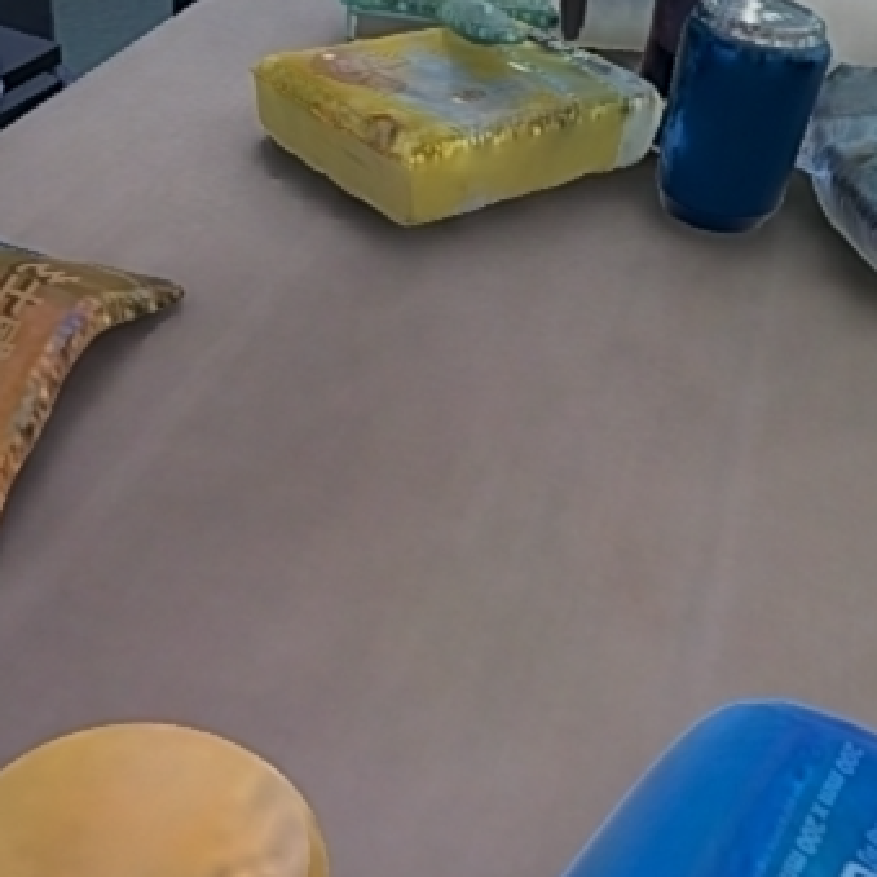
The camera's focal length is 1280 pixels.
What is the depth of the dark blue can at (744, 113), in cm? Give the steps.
Real size ≈ 6.1 cm
Endpoints: (670, 89), (804, 134)
Size in the image = √((804 - 670)² + (134 - 89)²) = 141 px
Distance from the camera = focal length × real size / size in the image = 1280 × 6.1 / 141 = 55.4 cm
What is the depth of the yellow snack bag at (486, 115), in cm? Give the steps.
Real size ≈ 17.0 cm
Endpoints: (285, 149), (654, 88)
Size in the image = √((654 - 285)² + (149 - 88)²) = 374 px
Distance from the camera = focal length × real size / size in the image = 1280 × 17.0 / 374 = 58.2 cm
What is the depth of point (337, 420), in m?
0.425
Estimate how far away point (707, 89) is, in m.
0.530
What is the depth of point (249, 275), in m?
0.484
